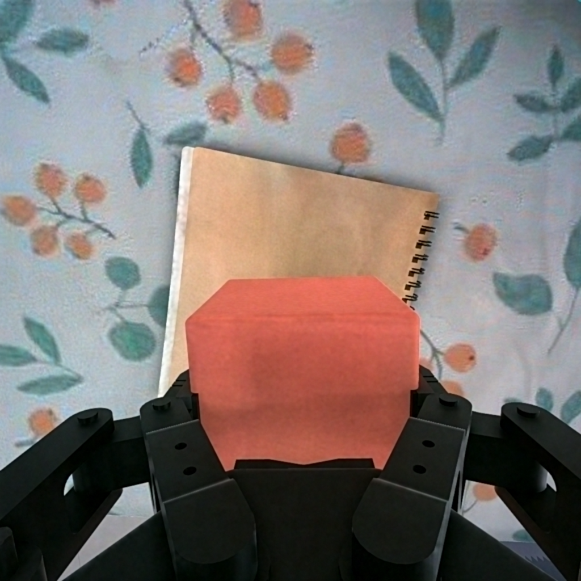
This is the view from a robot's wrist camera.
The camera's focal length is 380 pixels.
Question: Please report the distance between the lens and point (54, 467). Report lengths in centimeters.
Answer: That's 8.3 cm.

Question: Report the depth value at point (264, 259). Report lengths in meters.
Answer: The camera is 0.232 m from point (264, 259).

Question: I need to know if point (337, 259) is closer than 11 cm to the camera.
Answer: No

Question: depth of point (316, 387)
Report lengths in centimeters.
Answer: It's about 11.6 cm away.

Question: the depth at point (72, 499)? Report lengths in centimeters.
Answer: Depth: 10.1 cm.

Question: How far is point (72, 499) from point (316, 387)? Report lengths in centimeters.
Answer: About 7.2 cm apart.

